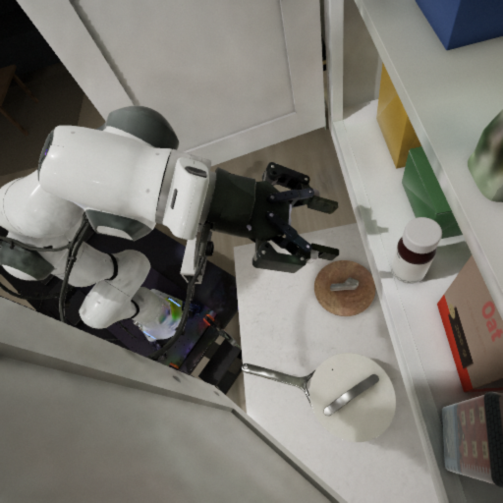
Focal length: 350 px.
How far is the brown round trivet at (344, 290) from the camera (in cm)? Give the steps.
Real size ~ 18.3 cm
Endpoints: (344, 260), (344, 316)
Apparent size = 316 - 260 = 56 px
Distance = focal length * real size / apparent size = 350 * 18.3 / 56 = 114.4 cm
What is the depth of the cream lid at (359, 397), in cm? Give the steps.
Real size ~ 20.2 cm
Endpoints: (309, 397), (395, 397)
Apparent size = 395 - 309 = 86 px
Distance = focal length * real size / apparent size = 350 * 20.2 / 86 = 82.2 cm
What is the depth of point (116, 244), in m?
1.618
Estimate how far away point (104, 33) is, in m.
0.484
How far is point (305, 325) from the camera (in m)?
1.067
